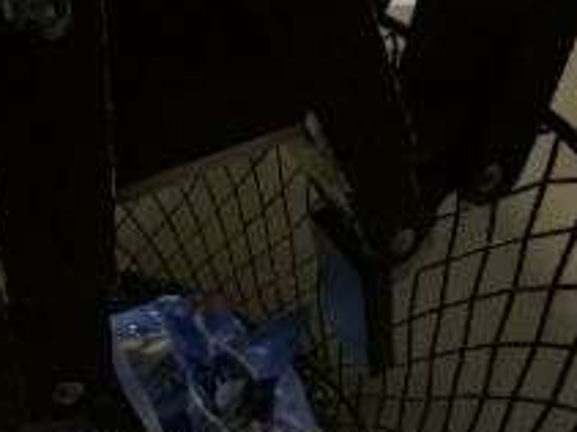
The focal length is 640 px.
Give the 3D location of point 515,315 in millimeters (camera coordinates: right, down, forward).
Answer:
(81, 36, 217)

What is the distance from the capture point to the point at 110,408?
10.4cm

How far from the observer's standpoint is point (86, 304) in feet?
0.29

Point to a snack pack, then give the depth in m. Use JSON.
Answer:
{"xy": [250, 408], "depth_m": 0.116}

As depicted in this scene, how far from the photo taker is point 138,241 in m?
0.24

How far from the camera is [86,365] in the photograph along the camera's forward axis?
0.10 meters

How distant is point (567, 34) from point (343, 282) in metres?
0.06

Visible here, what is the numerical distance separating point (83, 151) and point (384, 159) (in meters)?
0.04

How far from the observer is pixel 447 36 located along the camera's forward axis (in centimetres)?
11.0

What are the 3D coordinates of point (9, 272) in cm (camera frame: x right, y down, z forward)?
(-3.0, 0.6, 7.5)

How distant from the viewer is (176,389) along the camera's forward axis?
0.15 m

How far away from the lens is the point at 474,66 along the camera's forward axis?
0.345 ft

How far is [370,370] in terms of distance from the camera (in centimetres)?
13.7

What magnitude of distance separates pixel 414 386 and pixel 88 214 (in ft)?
0.48
